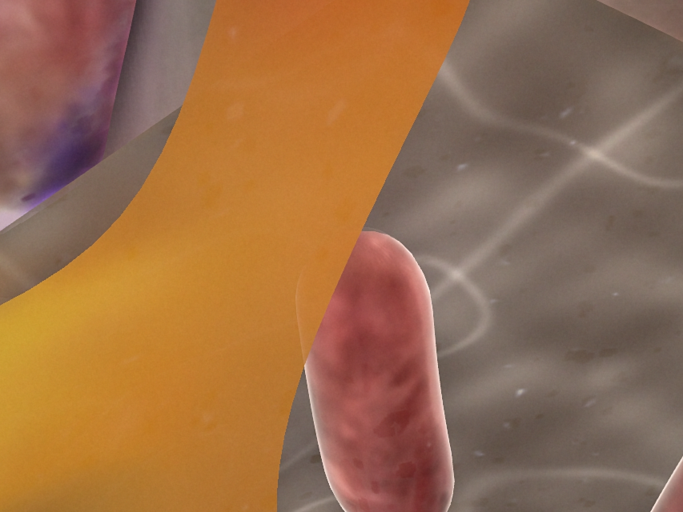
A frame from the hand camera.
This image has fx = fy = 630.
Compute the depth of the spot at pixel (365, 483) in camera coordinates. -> Roughly 0.153 metres
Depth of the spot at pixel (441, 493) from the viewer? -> Roughly 0.158 metres
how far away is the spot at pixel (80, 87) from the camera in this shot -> Roughly 0.132 metres
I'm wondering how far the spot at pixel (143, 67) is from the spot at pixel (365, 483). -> Roughly 0.115 metres
